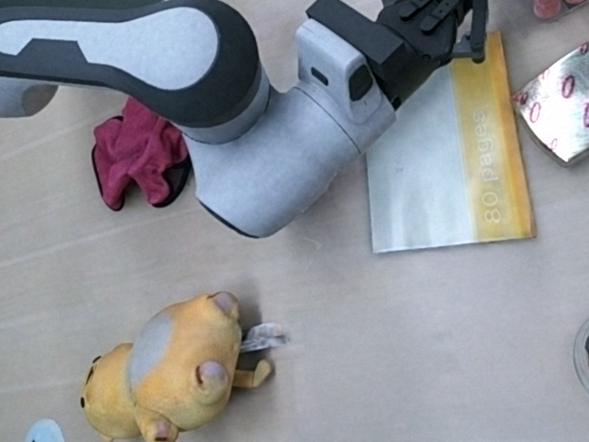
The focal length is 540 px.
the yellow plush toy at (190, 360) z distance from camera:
0.528 meters
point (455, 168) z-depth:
0.528 meters
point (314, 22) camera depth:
0.422 meters
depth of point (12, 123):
0.897 meters
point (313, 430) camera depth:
0.559 meters
